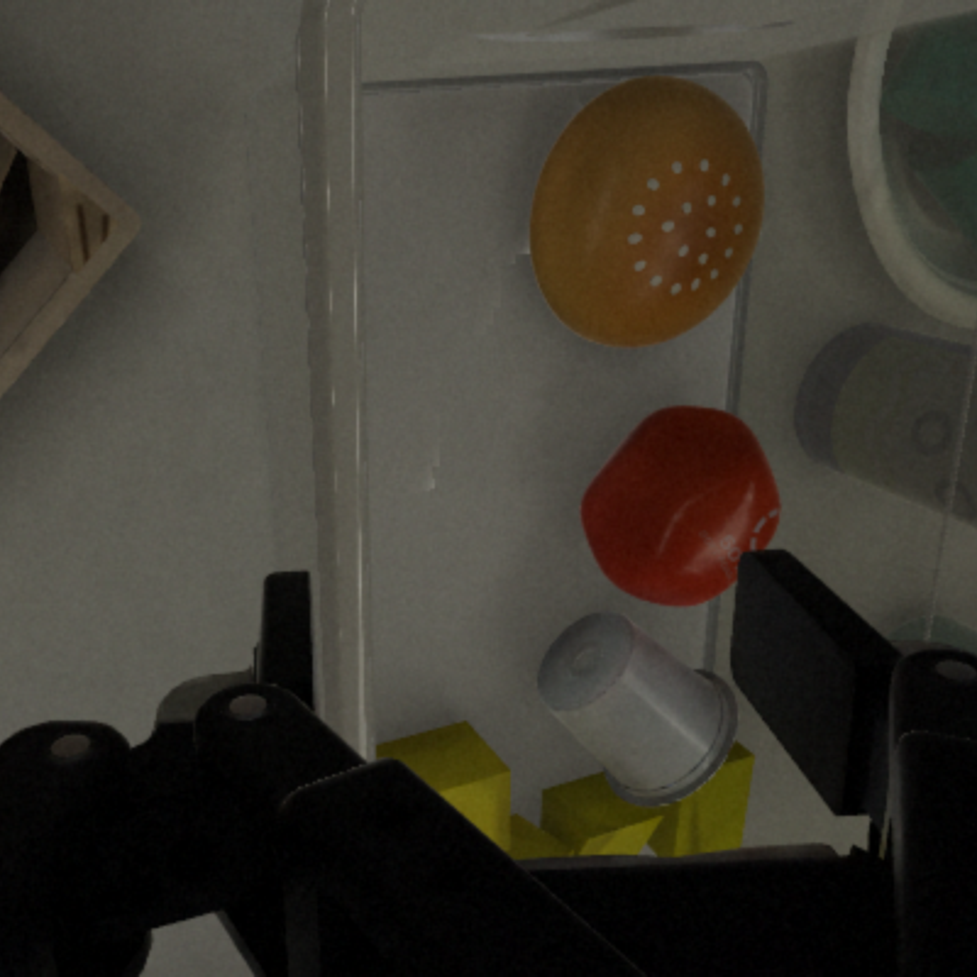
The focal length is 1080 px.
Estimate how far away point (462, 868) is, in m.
0.083
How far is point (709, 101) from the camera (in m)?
0.282
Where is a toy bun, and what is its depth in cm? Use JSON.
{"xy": [628, 203], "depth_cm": 27.4}
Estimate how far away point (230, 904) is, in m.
0.117
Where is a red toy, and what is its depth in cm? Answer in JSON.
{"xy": [702, 467], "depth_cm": 29.6}
